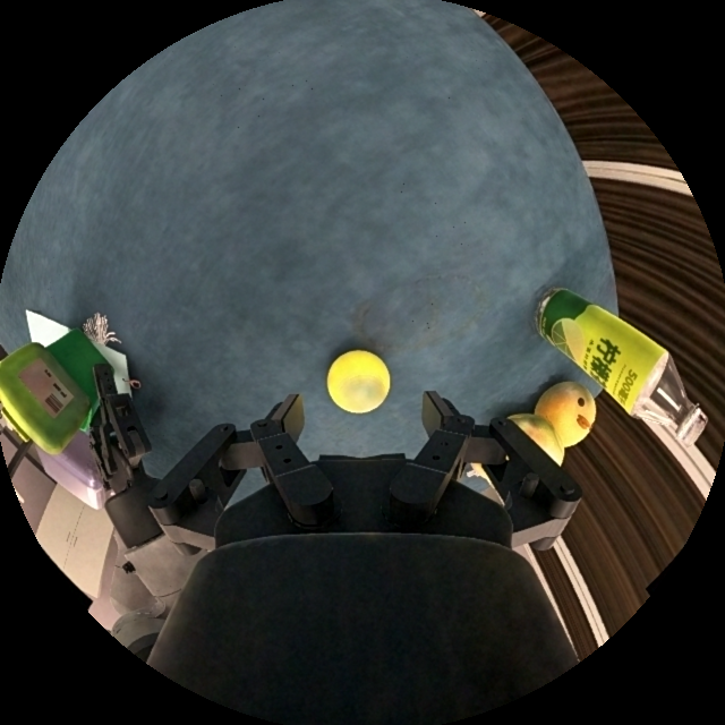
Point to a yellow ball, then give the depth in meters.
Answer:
(352, 383), 0.181 meters

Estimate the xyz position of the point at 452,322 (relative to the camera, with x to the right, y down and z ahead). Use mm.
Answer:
(82, -37, 220)

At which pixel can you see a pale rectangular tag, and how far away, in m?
(116,359), 0.171 m

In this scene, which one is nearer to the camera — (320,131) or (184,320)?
(320,131)

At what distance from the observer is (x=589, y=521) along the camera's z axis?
1.301ft

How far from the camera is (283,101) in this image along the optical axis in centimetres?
10.4

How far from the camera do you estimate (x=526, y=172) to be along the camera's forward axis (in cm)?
14.9

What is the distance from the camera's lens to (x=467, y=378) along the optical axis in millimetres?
261

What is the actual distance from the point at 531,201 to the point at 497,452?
22.1cm

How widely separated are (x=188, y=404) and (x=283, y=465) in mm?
217

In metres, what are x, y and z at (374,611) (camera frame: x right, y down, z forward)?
(0.001, 0.024, 0.016)

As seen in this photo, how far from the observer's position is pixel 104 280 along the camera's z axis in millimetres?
136

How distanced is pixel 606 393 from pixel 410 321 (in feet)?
1.986

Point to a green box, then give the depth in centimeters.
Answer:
[78, 390], 11.6 centimeters

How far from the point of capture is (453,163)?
145mm

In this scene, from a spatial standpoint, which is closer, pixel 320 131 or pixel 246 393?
pixel 320 131

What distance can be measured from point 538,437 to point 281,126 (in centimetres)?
38.8

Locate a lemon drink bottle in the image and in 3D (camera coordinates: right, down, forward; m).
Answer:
[606,339], at (0.196, -0.019, 0.138)

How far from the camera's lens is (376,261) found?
0.182m

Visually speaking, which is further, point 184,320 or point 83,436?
point 83,436

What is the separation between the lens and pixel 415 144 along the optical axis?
0.444 ft
